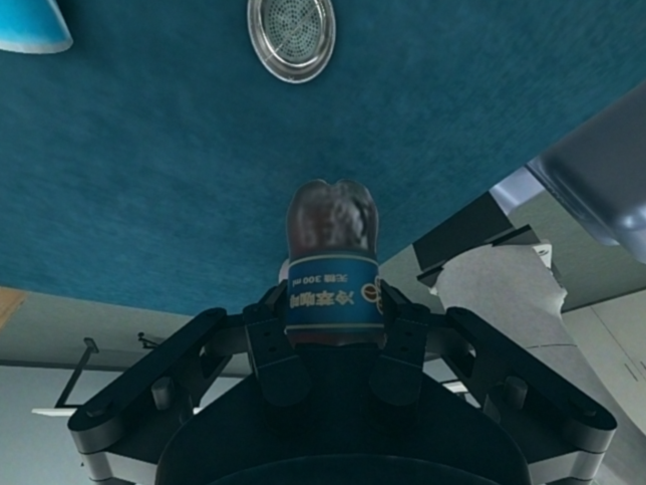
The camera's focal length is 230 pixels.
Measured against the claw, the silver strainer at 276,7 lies left.
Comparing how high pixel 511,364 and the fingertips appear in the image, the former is lower.
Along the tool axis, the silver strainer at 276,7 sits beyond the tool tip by 0.035 m.
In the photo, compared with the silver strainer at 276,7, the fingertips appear lower.
